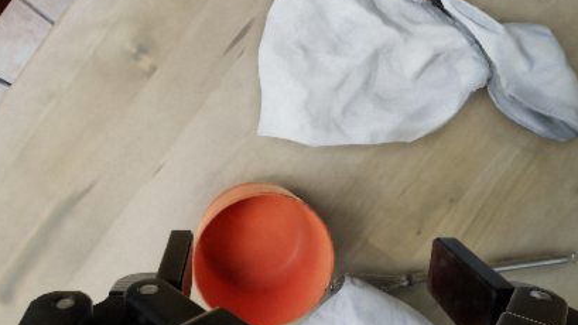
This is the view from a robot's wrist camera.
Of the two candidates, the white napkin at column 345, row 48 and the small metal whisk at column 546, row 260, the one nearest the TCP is the white napkin.
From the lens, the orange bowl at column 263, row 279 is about 272 millimeters away.
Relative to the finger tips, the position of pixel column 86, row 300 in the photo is lower.
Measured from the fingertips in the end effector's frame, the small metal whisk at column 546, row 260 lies 177 millimeters right, 62 millimeters down and 102 millimeters forward.
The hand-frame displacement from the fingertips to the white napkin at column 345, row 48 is 38 millimeters right, 72 millimeters up and 107 millimeters forward.
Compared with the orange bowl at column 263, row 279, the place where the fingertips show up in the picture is higher.
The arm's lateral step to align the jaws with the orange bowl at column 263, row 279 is 9 millimeters left.
